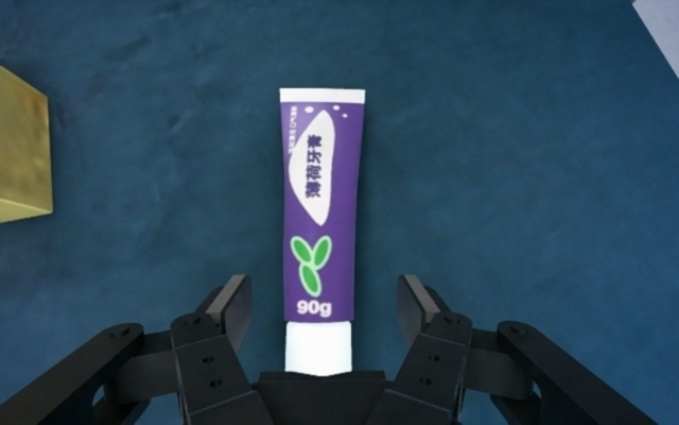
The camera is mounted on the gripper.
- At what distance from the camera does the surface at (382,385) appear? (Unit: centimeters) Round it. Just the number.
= 8
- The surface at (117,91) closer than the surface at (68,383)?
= No
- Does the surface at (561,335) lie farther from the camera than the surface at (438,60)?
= No
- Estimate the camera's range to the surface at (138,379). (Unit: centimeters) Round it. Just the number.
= 10
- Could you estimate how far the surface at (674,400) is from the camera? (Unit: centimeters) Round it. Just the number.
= 18
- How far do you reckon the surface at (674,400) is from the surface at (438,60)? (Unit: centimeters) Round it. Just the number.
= 23
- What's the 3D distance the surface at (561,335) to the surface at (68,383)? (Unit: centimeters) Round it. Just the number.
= 21
